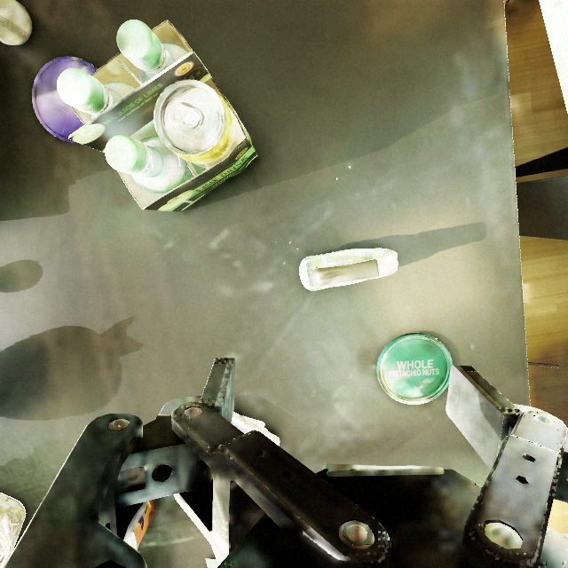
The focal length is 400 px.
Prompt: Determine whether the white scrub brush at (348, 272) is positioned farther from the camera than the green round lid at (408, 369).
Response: no

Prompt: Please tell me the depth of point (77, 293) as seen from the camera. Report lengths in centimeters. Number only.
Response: 47.8

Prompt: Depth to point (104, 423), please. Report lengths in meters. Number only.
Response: 0.104

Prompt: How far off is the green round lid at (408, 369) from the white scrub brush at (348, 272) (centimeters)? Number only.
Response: 16.1

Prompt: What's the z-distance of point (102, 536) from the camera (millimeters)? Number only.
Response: 71

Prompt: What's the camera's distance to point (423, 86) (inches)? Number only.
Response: 16.6

